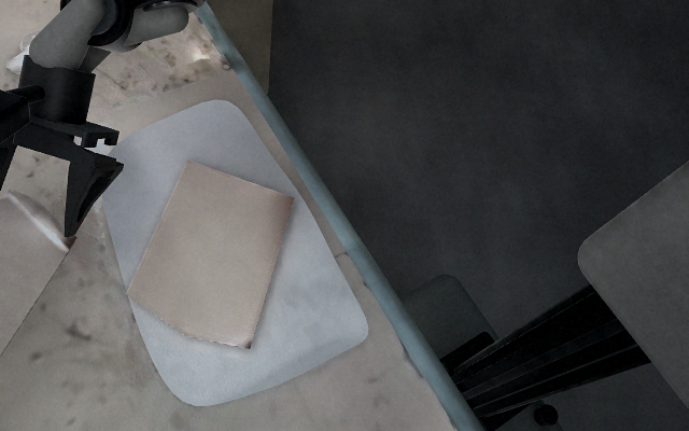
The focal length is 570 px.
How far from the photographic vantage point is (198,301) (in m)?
0.58

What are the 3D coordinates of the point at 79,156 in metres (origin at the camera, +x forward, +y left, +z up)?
(0.472, 0.221, 0.049)

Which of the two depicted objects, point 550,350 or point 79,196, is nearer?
point 79,196

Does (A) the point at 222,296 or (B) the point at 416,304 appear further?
(B) the point at 416,304

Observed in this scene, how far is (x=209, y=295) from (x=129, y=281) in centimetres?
8.4

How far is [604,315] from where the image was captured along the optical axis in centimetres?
64.1

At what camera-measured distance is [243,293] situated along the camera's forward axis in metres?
0.59

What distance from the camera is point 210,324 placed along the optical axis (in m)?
0.57

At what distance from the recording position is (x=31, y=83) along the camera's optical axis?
468mm

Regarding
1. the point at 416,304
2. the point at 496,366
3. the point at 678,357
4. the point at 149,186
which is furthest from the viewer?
the point at 416,304

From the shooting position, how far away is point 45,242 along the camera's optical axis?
512mm

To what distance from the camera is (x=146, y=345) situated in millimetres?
558

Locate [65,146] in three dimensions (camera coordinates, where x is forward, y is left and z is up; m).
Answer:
(0.473, 0.233, 0.058)

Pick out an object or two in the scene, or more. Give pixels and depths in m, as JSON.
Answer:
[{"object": "beige panel", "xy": [241, 235], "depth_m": 0.614}]

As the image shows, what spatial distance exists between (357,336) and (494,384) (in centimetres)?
41.8

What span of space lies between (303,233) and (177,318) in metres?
0.16

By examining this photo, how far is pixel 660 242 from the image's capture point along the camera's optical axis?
1.209 ft

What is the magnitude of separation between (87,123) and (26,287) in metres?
0.15
